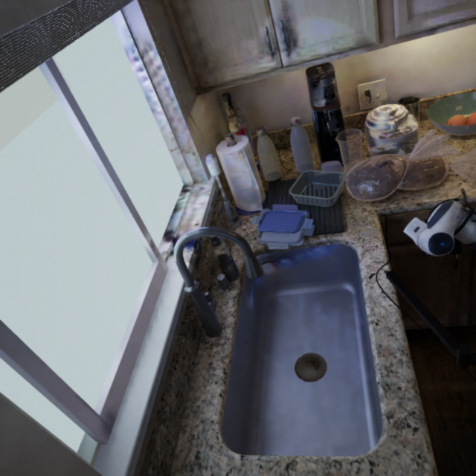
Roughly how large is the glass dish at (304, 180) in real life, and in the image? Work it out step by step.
Physical span ~ 20.5 cm
Endpoints: (291, 186), (342, 190)
Span in pixels = sqrt((342 - 291)**2 + (190 - 186)**2) = 51 px
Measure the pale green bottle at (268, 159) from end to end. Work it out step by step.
Physical span ~ 25.5 cm
Endpoints: (259, 127), (275, 181)
Span in pixels = sqrt((275 - 259)**2 + (181 - 127)**2) = 56 px
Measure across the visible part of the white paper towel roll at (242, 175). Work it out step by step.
Physical span ~ 35.2 cm
Endpoints: (229, 133), (255, 213)
Span in pixels = sqrt((255 - 229)**2 + (213 - 133)**2) = 84 px
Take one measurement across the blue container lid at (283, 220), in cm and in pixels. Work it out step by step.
Physical span ~ 25.0 cm
Endpoints: (252, 220), (313, 220)
Span in pixels = 313 - 252 = 61 px
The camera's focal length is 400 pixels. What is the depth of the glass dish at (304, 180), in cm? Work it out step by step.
Distance = focal length * physical span / span in pixels = 400 * 20.5 / 51 = 160.8 cm
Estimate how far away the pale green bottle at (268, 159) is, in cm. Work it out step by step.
Distance = focal length * physical span / span in pixels = 400 * 25.5 / 56 = 182.1 cm
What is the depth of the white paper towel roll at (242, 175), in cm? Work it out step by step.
Distance = focal length * physical span / span in pixels = 400 * 35.2 / 84 = 167.6 cm
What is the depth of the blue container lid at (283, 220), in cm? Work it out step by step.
Distance = focal length * physical span / span in pixels = 400 * 25.0 / 61 = 163.9 cm
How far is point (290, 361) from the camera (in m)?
1.426
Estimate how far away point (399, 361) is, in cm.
105.8
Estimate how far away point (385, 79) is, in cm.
184.1
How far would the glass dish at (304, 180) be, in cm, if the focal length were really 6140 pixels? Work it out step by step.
Distance = focal length * physical span / span in pixels = 6140 * 20.5 / 51 = 2468.0 cm
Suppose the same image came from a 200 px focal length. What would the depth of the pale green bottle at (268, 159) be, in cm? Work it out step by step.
Distance = focal length * physical span / span in pixels = 200 * 25.5 / 56 = 91.1 cm
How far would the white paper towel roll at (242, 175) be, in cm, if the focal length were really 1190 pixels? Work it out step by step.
Distance = focal length * physical span / span in pixels = 1190 * 35.2 / 84 = 498.7 cm
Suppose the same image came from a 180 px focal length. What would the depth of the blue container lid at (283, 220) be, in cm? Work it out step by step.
Distance = focal length * physical span / span in pixels = 180 * 25.0 / 61 = 73.8 cm
